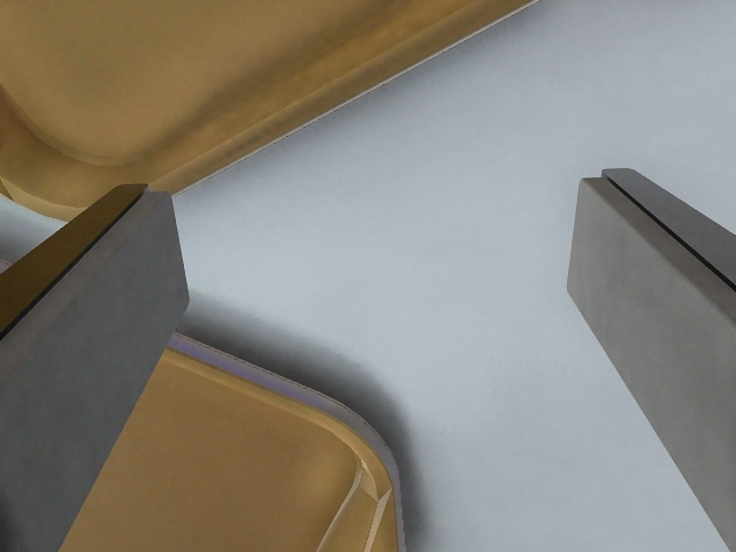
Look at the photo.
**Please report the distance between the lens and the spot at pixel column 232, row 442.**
21.5 cm

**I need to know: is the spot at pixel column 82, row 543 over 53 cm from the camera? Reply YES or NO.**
NO

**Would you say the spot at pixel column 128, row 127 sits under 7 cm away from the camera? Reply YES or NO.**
NO

